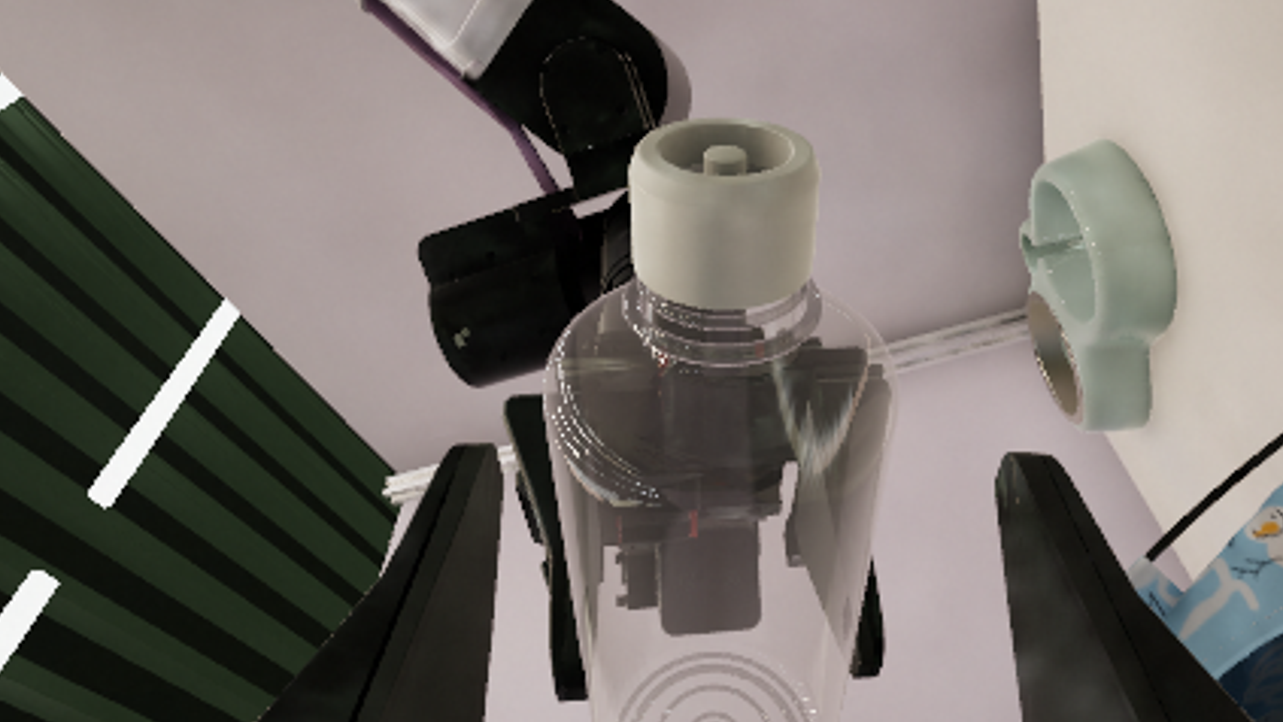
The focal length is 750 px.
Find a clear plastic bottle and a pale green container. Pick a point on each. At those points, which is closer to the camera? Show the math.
Clear plastic bottle: pixel (717, 705), depth ≈ 12.5 cm
Pale green container: pixel (1093, 232), depth ≈ 53.7 cm
Comparison: 12.5 < 53.7
Closer to the camera: clear plastic bottle
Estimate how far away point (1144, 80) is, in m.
0.495
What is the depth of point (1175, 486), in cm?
64.7
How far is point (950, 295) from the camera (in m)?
0.938
